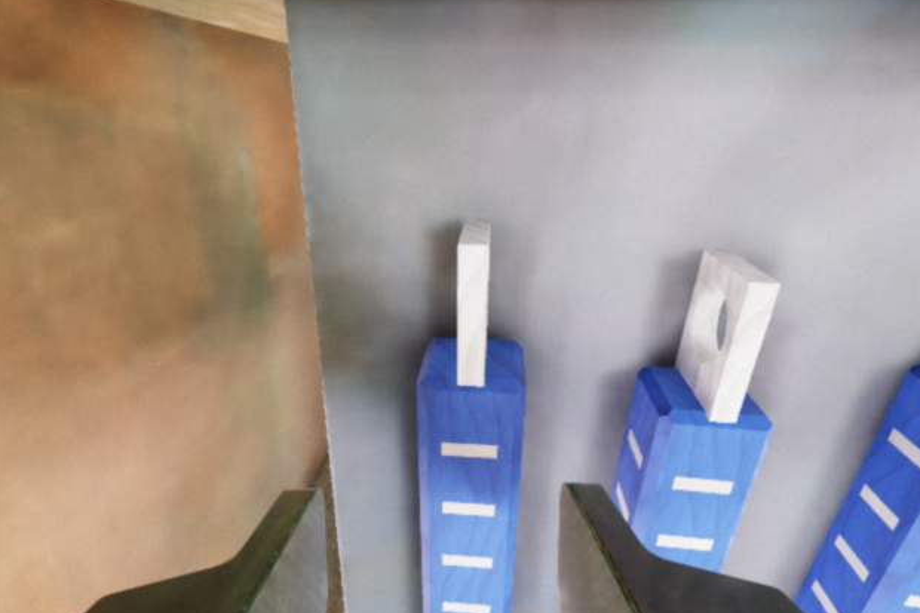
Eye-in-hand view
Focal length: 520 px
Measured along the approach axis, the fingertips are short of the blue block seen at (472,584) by 0.031 m.
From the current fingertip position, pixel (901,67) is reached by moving 0.078 m right, 0.077 m up and 0.016 m forward.
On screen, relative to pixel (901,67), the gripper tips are lower.
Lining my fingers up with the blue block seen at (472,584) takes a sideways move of 0.007 m right.
